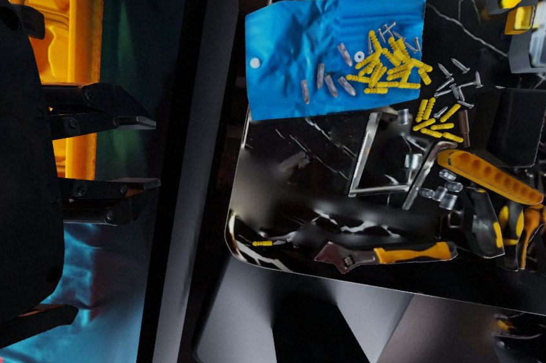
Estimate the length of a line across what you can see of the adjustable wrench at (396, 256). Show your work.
True size ~ 17.2 cm
Edge pixels: (312, 256), (456, 256)
Size in pixels = 456 - 312 = 144 px
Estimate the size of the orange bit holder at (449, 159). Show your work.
True size ~ 12.6 cm
Edge pixels: (442, 151), (542, 200)
Size in pixels = sqrt((542 - 442)**2 + (200 - 151)**2) = 111 px
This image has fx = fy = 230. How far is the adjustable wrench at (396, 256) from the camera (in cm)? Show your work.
Depth = focal length * true size / size in pixels = 230 * 17.2 / 144 = 27.5 cm
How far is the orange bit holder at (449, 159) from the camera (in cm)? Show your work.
Depth = focal length * true size / size in pixels = 230 * 12.6 / 111 = 26.1 cm
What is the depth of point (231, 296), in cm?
63.6
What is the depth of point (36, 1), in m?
0.203
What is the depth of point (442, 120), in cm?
24.6
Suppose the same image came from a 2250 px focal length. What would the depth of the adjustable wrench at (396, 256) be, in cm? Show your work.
Depth = focal length * true size / size in pixels = 2250 * 17.2 / 144 = 268.8 cm
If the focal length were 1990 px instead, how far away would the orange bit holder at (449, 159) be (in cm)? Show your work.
Depth = focal length * true size / size in pixels = 1990 * 12.6 / 111 = 225.9 cm
